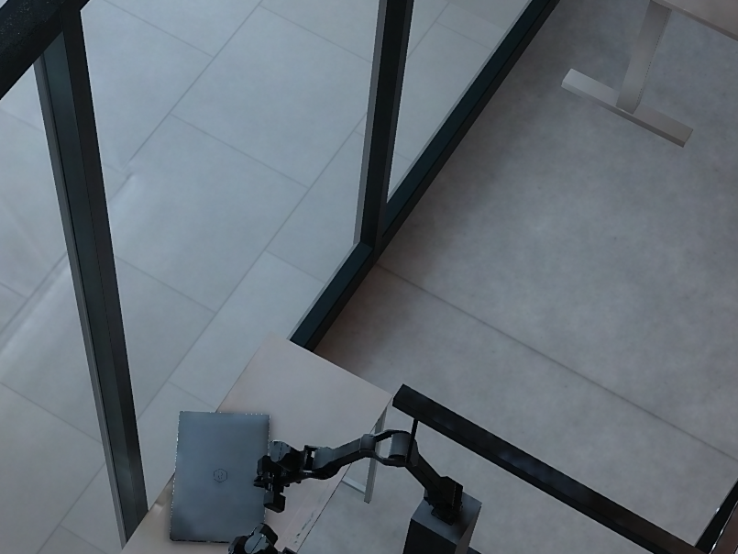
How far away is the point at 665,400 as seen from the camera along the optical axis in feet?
18.004

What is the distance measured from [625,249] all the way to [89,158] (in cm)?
305.3

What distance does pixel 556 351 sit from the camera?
218.65 inches

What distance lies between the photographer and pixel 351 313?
5577mm

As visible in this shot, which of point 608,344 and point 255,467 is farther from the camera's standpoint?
point 608,344

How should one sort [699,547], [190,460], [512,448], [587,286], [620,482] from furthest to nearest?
[587,286] > [620,482] > [190,460] > [699,547] > [512,448]

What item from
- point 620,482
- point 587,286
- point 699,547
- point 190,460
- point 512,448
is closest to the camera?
point 512,448

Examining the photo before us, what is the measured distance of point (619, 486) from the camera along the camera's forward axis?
17.456 ft

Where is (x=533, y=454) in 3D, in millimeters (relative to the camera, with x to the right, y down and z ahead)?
(531, 574, 5358)

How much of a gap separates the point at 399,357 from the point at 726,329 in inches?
44.25

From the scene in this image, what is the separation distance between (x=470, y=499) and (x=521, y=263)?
1493 mm

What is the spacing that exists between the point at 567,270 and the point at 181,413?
5.717 ft

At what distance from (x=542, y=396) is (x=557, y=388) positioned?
0.062 metres

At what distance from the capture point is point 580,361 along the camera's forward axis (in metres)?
5.540

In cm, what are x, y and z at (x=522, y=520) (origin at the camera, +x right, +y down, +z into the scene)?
(48.5, 77.1, 524.0)

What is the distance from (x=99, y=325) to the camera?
3.626 metres

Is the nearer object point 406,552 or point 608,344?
point 406,552

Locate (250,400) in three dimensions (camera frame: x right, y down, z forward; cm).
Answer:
(-32.8, 34.2, 457.5)

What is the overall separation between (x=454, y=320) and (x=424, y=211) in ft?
1.453

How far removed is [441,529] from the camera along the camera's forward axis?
4.344 m

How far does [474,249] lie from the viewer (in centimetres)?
573.5

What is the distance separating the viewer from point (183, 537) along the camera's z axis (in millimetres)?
4334

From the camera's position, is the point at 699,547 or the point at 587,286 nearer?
the point at 699,547
